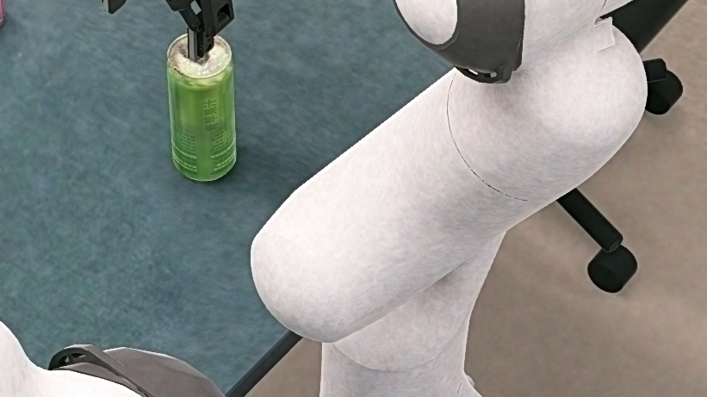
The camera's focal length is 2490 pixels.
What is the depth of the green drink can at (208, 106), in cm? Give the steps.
True size ≈ 5.7 cm
Edge pixels: (169, 108), (234, 105)
Apparent size = sqrt((234 - 169)^2 + (108 - 105)^2) = 65 px
Depth = focal length * true size / apparent size = 2490 * 5.7 / 65 = 218.4 cm
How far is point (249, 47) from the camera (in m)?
2.389
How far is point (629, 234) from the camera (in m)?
3.194
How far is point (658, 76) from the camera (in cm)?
329.5
